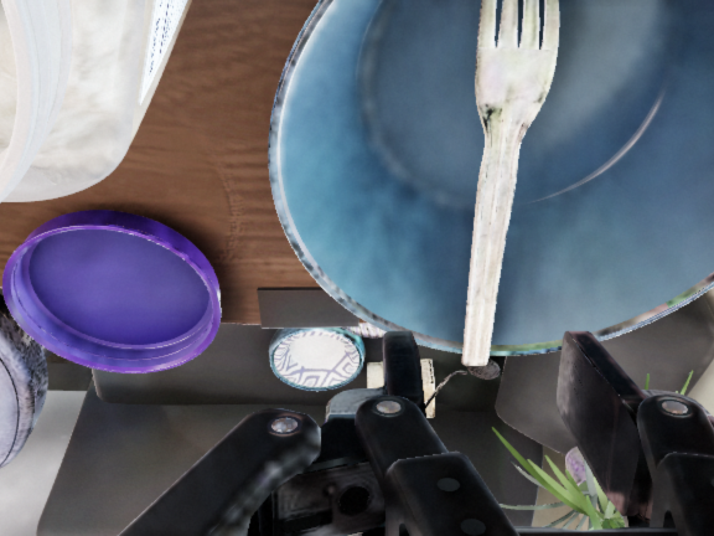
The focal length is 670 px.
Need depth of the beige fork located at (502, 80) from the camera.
Measured from the camera, the beige fork located at (502, 80) is 21.9 cm away.
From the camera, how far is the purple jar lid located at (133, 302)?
Relative to the camera, the purple jar lid located at (133, 302) sits at a depth of 32.7 cm.
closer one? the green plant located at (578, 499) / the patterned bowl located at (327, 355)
Out of the green plant located at (578, 499) and the patterned bowl located at (327, 355), closest to the camera is the green plant.
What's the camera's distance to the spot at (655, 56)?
The distance between the lens and the spot at (655, 56) is 24.6 cm.
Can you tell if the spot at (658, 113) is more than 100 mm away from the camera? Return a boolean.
true
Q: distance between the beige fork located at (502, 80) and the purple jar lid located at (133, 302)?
The real-world distance between the beige fork located at (502, 80) and the purple jar lid located at (133, 302) is approximately 20.4 cm.
